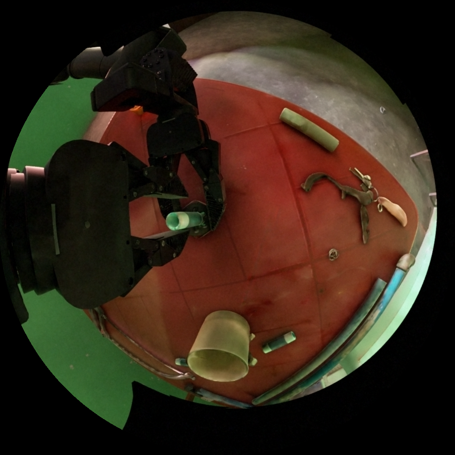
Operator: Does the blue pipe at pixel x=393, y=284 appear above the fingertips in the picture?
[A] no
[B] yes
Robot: A
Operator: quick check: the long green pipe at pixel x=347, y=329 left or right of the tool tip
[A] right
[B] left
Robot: A
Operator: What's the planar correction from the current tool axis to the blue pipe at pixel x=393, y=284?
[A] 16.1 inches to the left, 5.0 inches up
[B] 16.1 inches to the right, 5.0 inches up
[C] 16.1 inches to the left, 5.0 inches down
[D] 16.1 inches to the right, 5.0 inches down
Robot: D
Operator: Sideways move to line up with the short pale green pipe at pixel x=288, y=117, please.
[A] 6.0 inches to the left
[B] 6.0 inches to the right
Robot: B
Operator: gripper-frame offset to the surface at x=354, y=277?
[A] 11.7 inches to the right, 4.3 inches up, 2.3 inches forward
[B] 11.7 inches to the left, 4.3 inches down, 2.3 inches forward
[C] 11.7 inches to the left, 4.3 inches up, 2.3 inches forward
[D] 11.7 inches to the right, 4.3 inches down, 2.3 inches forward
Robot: D
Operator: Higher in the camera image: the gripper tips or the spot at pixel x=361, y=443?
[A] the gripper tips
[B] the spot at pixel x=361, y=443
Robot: A
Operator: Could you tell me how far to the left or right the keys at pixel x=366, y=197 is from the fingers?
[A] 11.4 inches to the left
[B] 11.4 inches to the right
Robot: B
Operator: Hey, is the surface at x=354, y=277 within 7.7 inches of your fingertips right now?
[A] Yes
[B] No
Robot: B
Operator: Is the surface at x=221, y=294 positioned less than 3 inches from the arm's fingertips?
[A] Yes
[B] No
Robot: B
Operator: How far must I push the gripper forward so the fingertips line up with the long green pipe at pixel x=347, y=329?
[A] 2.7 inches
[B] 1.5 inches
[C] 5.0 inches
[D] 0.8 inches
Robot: B
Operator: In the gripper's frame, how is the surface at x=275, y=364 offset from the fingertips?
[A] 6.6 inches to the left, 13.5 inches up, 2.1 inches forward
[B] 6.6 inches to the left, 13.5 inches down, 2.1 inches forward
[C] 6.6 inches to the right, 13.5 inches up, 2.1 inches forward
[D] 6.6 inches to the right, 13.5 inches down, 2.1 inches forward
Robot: D
